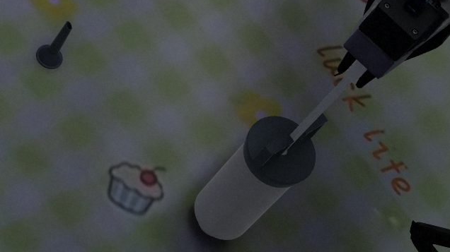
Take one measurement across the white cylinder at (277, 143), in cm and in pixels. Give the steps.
Physical span ≈ 5.2 cm
Opposite edges: (256, 121), (309, 175)
Span in the image = √((309 − 256)² + (175 − 121)²) = 76 px
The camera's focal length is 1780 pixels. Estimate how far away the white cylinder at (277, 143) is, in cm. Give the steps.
Distance = focal length × physical span / span in the image = 1780 × 5.2 / 76 = 121.8 cm
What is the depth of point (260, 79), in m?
1.401
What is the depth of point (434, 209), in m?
1.408
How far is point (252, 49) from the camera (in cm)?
141.2
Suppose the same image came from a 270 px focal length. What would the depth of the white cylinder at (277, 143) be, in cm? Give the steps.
Distance = focal length × physical span / span in the image = 270 × 5.2 / 76 = 18.5 cm
